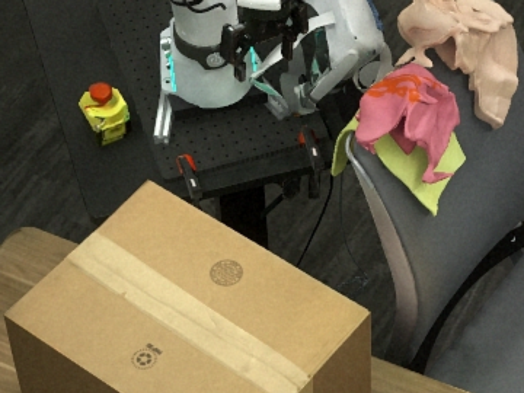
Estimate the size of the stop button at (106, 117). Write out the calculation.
Physical span ≈ 11.3 cm
Endpoints: (94, 83), (115, 141)
Span in the image = √((115 - 94)² + (141 - 83)²) = 62 px
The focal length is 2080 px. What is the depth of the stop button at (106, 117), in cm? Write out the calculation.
Depth = focal length × physical span / span in the image = 2080 × 11.3 / 62 = 379.1 cm
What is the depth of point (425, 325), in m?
3.596
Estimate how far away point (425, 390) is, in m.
3.498
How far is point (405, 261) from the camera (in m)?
3.504
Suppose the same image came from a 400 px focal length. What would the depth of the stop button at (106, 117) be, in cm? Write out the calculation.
Depth = focal length × physical span / span in the image = 400 × 11.3 / 62 = 72.9 cm
